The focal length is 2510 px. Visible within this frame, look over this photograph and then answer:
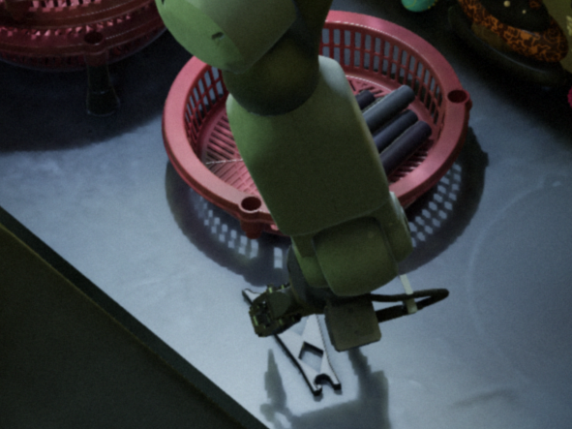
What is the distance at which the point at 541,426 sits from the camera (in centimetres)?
233.7

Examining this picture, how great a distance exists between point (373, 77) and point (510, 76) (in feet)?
0.483

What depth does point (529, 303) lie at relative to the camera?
8.021 ft

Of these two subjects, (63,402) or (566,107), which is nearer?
(566,107)

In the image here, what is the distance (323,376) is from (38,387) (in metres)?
0.599

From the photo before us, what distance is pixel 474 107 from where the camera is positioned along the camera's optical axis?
2.642m

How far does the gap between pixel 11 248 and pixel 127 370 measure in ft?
0.823

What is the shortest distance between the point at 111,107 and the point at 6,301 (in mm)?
422

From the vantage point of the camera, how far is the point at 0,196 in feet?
8.475

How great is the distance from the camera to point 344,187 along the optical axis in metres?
1.992

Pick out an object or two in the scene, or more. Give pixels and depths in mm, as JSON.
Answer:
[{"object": "dark gray tube", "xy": [381, 112], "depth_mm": 2578}, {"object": "gray triangular bracket", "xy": [310, 332], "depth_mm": 2421}, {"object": "pink basket", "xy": [449, 117], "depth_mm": 2532}]

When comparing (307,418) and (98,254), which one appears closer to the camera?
(307,418)

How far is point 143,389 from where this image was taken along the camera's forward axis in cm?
287.9

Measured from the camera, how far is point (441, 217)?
2532 mm

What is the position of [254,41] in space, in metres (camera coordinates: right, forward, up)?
(-0.023, 1.793, 0.124)

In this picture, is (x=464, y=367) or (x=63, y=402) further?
(x=63, y=402)

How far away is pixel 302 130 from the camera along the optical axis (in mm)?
1921

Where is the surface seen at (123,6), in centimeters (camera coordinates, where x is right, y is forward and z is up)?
(-16.7, 257.7, 21.4)
